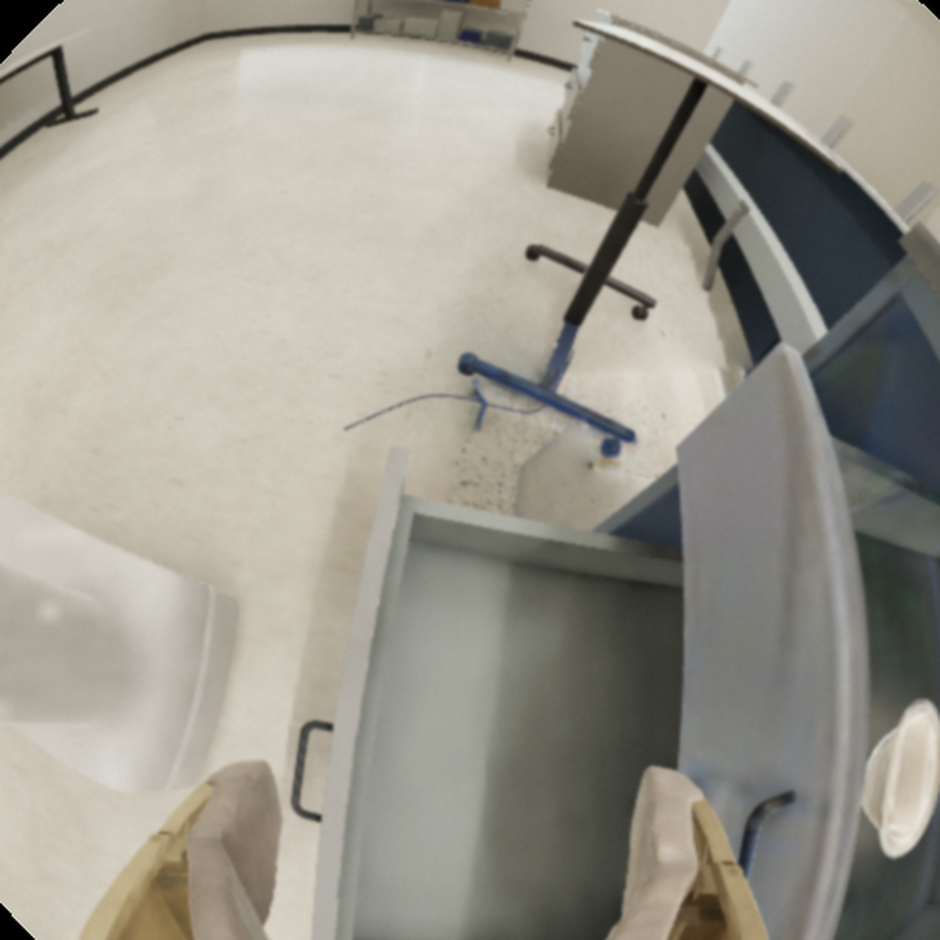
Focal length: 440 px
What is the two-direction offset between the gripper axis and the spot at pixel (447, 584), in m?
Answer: left 0.04 m, then down 0.04 m
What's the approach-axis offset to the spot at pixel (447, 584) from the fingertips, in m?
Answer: about 0.38 m
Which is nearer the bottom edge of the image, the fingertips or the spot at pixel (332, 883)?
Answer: the spot at pixel (332, 883)
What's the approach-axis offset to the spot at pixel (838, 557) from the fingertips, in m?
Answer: about 0.07 m
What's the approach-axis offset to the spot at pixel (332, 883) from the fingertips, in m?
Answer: about 0.12 m
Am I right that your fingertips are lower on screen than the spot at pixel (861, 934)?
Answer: no
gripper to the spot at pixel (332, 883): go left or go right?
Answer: left
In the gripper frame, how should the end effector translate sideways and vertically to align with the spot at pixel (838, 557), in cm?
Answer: right 18 cm, then up 5 cm
